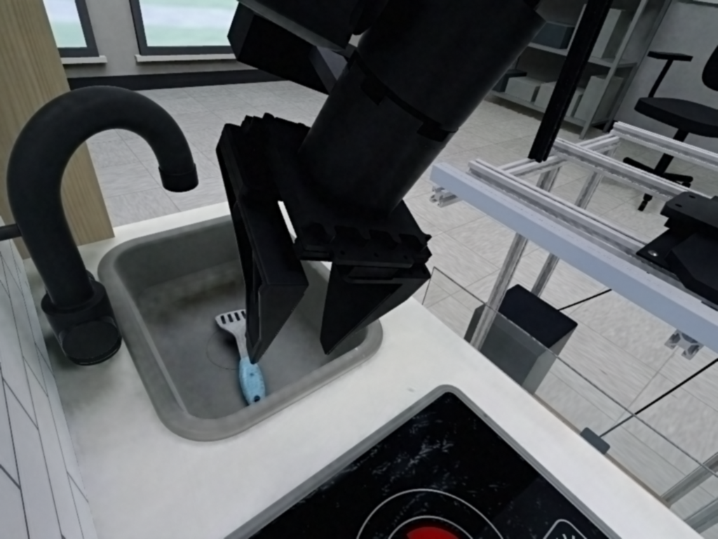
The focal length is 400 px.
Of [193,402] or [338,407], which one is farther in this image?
[193,402]

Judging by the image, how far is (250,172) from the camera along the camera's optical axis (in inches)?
7.86

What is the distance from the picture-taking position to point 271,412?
272mm

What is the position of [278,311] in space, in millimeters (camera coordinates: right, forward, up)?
(-38, 190, -20)

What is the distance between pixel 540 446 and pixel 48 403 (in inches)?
11.96

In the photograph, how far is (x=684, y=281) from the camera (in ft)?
1.08

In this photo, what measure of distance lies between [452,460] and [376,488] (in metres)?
0.05

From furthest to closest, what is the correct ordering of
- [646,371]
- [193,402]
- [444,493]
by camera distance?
1. [646,371]
2. [193,402]
3. [444,493]

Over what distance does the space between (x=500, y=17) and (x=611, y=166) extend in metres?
0.52

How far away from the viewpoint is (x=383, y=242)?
20.2cm

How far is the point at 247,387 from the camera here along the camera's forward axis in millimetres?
354

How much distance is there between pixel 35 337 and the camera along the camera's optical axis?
265 mm

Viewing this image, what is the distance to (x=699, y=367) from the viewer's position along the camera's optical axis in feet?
4.33

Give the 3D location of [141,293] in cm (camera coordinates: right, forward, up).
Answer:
(-22.7, 42.4, -2.5)

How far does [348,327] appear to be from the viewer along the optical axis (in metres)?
0.25

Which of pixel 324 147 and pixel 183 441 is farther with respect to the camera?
pixel 183 441

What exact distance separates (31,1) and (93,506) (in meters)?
0.33

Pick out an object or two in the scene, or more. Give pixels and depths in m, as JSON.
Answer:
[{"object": "spatula", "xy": [256, 391], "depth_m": 0.353}]
